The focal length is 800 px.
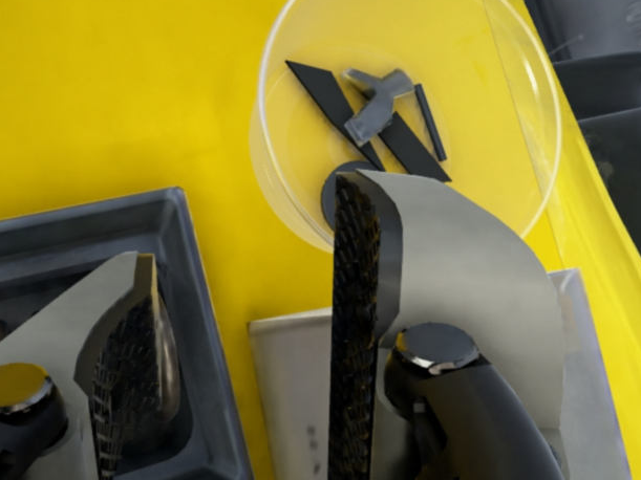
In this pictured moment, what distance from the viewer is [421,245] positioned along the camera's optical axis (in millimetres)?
88

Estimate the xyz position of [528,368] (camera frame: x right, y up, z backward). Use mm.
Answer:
(22, -14, -87)

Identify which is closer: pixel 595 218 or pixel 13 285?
pixel 13 285

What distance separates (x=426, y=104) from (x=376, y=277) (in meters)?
0.310

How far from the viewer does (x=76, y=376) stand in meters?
0.095

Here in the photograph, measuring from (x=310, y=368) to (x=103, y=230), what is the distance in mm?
96

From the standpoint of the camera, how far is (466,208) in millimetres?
94

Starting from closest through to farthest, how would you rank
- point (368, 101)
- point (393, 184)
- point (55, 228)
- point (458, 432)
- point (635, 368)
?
point (458, 432) < point (393, 184) < point (55, 228) < point (368, 101) < point (635, 368)

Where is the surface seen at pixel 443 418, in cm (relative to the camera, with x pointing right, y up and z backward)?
(1.1, -1.5, -6.9)

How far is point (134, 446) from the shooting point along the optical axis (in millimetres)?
325

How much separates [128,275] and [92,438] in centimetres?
2.7

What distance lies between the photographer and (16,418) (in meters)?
0.077

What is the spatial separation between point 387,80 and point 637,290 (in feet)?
0.768

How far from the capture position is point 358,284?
0.338 ft

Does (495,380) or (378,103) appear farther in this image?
(378,103)

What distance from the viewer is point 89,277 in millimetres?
114

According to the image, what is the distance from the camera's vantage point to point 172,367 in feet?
0.933

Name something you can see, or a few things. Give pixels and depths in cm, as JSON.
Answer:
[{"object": "black pin", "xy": [428, 112], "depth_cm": 39.2}, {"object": "flat black strip", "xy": [341, 112], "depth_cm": 37.4}]
